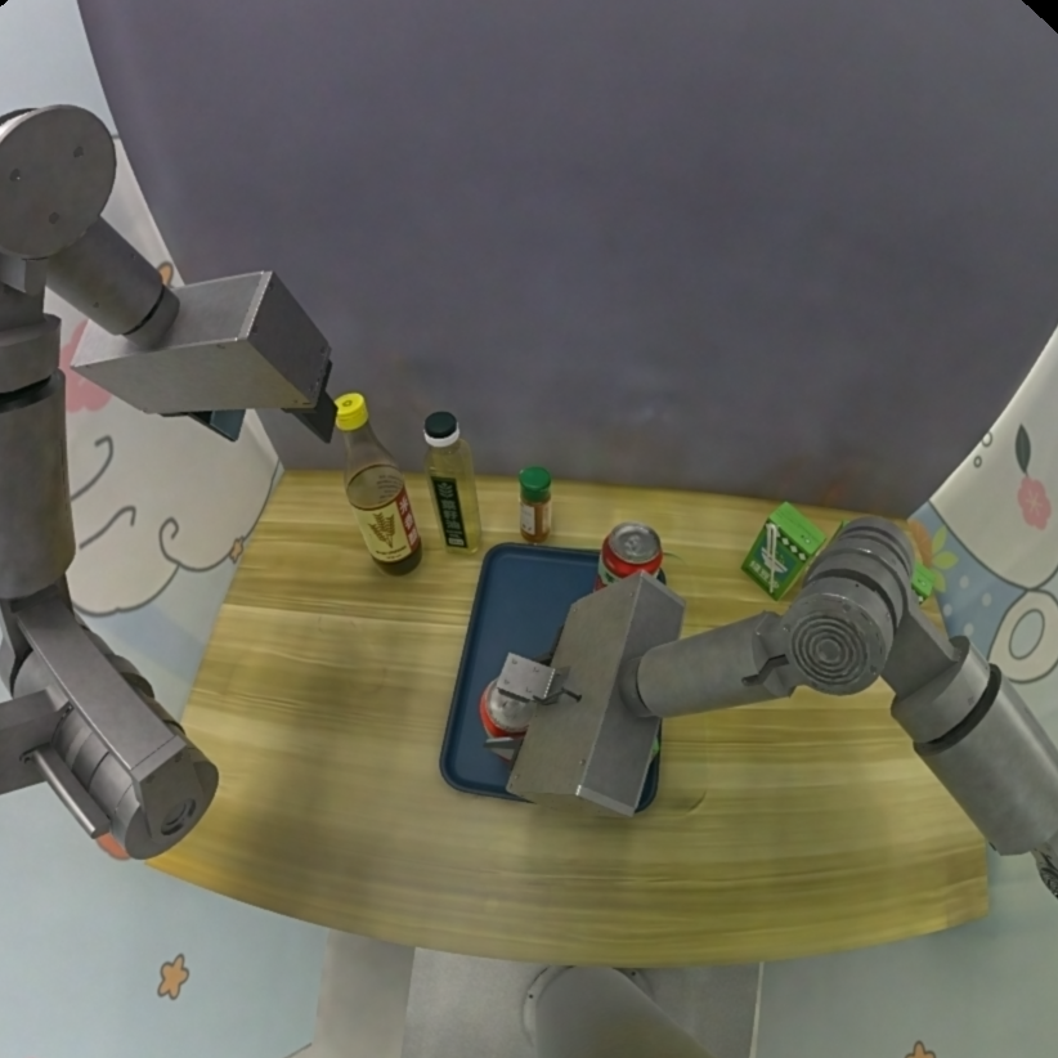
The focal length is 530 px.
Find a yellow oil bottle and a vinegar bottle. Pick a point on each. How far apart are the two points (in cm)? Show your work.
Yellow oil bottle: pixel (449, 453), depth ≈ 50.9 cm
Vinegar bottle: pixel (385, 502), depth ≈ 51.9 cm
Gap in the image plane ≈ 8.0 cm
Depth gap = 51.9 - 50.9 = 1.0 cm
Distance = √(gap in the image plane² + depth gap²) = √(8.0² + 1.0²) = 8.1 cm
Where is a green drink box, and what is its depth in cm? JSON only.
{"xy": [780, 545], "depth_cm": 54.2}
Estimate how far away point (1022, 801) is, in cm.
15.7
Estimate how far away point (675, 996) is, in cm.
61.2
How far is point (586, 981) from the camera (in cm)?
52.8
